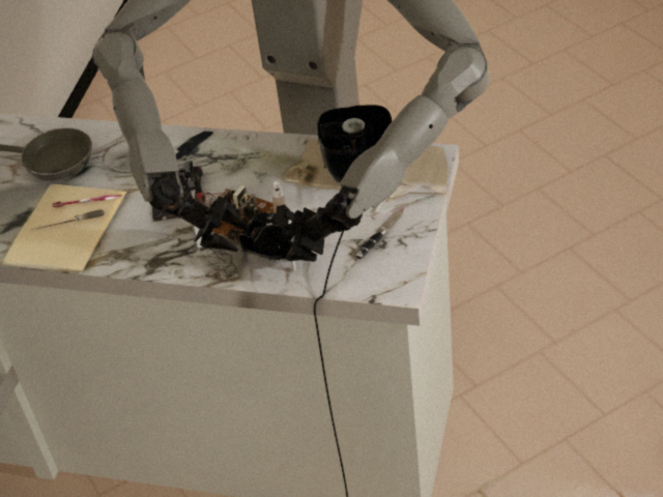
Judge whether the flat black strip at pixel 195,139 lies more than 2 m away from the camera. Return a boolean.
True
Find the depth of the pale yellow rectangular sheet at pixel 57,245. Give it in meters.
3.0
How far off is the frying pan at pixel 37,159 from whoever took this picture? Give it in meters.
3.3
At what distance from the camera does the kitchen knife at pixel 365,246 appear? Give it in meters.
2.9
Find the depth of pixel 316,116. Give it in meters.
3.3
